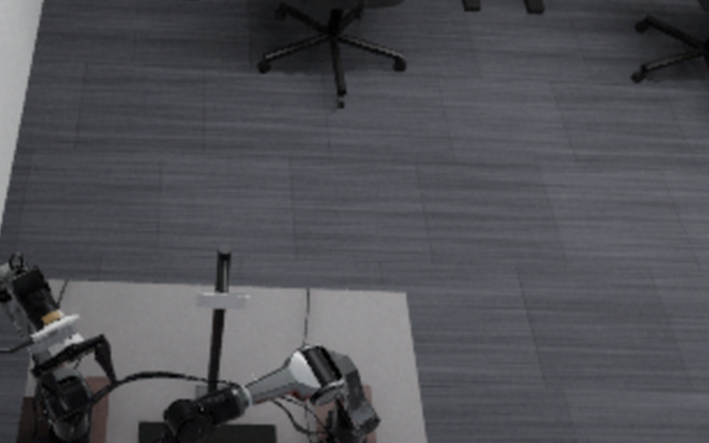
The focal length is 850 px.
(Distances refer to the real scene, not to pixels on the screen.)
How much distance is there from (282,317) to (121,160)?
4.665ft

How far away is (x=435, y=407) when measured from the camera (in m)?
2.772

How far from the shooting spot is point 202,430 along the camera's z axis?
4.434ft

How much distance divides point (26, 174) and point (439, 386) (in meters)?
1.688

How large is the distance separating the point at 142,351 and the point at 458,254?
1.540 m

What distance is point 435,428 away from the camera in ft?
8.940

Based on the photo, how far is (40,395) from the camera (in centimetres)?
154.6

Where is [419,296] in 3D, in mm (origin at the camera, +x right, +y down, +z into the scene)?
(221, 267, 3038)

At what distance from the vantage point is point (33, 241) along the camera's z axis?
288.8 centimetres

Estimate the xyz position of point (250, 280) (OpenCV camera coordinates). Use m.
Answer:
(-0.365, 0.208, 2.951)

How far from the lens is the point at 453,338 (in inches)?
116.29

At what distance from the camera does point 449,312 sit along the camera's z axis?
3.017 m

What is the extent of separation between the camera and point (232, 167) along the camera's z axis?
10.717 ft

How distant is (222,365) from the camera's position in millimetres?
1946

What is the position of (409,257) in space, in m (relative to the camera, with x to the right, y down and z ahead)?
(0.195, 0.134, 3.141)
